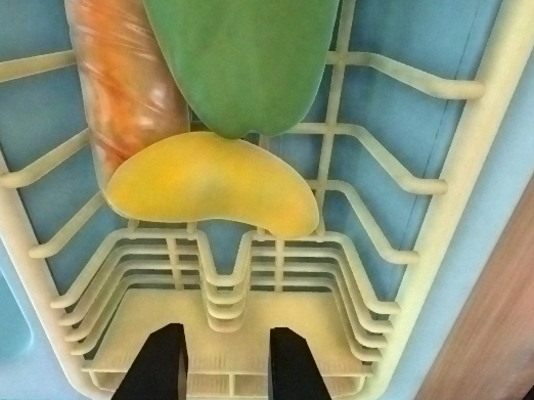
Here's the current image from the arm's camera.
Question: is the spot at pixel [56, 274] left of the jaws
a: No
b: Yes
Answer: b

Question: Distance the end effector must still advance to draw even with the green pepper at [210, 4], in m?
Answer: 0.009m

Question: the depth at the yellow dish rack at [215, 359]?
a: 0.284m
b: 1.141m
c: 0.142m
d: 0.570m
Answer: c

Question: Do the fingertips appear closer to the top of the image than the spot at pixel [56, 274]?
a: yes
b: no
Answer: b

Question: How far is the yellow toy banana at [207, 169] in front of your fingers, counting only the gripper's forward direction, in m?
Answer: 0.011m

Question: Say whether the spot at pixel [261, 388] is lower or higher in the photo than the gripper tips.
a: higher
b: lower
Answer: b

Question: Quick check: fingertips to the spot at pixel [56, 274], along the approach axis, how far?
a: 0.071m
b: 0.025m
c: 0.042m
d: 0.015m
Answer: d

